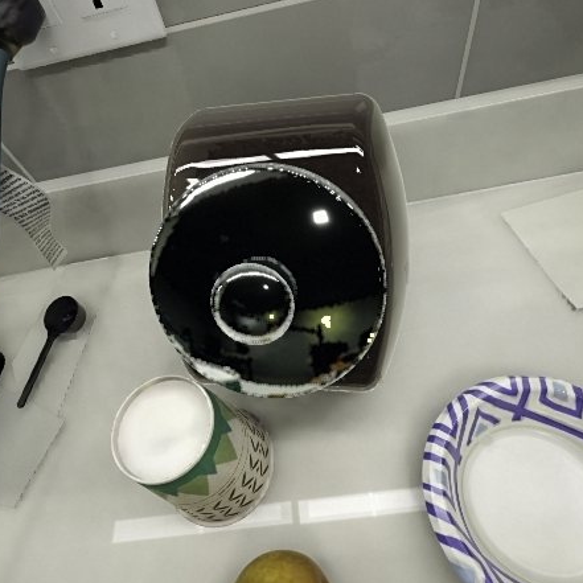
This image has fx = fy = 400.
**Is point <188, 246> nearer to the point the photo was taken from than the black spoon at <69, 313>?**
yes

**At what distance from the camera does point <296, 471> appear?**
Approximately 30.4 centimetres.

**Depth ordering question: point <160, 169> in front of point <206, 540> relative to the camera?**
no

